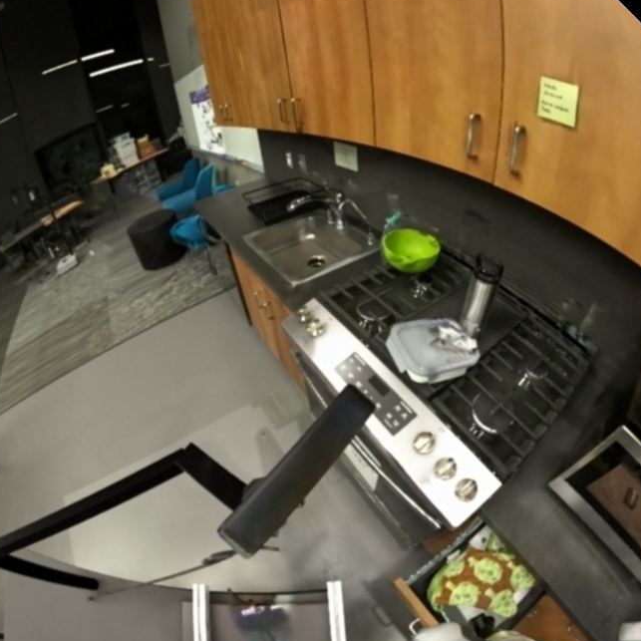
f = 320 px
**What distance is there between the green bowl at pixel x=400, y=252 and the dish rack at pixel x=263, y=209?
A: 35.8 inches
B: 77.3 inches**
A

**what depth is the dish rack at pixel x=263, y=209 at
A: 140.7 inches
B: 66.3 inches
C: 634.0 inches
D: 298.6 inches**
B

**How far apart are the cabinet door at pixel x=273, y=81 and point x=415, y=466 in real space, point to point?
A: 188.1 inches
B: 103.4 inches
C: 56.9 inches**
C

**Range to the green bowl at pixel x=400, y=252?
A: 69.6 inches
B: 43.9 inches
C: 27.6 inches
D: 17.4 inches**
B

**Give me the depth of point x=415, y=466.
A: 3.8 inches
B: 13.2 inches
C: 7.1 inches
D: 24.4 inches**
D

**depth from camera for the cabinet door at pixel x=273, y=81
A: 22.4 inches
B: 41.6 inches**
B

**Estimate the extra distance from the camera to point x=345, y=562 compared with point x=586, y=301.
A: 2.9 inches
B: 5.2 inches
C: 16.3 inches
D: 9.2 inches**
C

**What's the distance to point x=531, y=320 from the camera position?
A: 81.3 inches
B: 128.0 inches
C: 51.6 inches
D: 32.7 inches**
D

